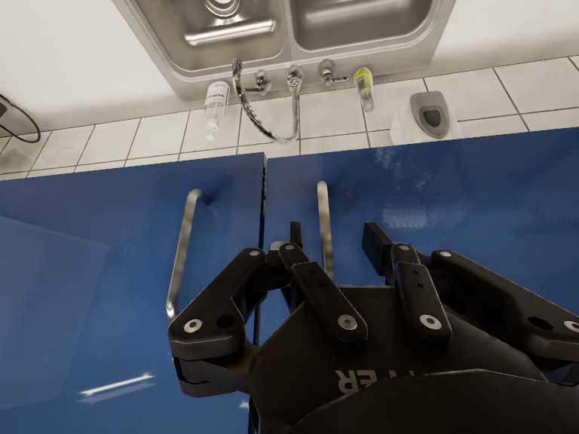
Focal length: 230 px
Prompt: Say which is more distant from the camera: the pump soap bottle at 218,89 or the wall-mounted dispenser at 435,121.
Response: the pump soap bottle

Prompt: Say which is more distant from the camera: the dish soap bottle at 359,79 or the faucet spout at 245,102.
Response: the dish soap bottle

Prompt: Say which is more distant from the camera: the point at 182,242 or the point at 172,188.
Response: the point at 172,188

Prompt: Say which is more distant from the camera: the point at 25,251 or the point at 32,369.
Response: the point at 25,251

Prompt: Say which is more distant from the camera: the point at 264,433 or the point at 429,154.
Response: the point at 429,154

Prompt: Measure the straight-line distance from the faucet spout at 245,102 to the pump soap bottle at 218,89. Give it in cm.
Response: 32.4 cm

